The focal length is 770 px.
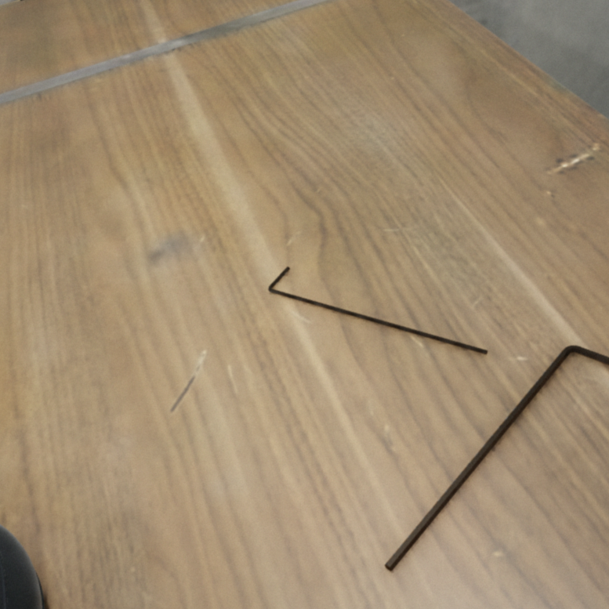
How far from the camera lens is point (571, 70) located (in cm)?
105.6

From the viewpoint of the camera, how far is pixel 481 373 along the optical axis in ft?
1.074

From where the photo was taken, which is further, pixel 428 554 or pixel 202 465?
pixel 202 465

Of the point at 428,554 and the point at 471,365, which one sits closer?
the point at 428,554

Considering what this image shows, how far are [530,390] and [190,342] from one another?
16.1 cm

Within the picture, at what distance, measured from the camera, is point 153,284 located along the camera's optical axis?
1.354 ft

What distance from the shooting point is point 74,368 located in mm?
376

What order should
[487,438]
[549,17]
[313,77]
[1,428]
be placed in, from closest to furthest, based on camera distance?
1. [487,438]
2. [1,428]
3. [313,77]
4. [549,17]

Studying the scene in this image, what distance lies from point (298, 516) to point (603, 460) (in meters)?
0.117

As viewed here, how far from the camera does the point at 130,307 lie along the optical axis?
1.320 ft

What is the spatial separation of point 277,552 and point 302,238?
0.187 meters

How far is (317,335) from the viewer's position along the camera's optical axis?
1.188 feet

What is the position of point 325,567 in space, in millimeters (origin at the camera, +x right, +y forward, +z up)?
(8, 274, -95)

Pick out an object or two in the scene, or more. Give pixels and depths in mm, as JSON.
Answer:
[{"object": "thin hex key", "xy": [278, 277], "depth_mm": 395}]

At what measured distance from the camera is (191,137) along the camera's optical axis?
1.714ft

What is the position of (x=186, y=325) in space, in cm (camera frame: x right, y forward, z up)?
(-5.9, 38.4, -1.1)

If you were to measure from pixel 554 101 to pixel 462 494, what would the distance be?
0.943 feet

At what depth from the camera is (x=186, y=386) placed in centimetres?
35.3
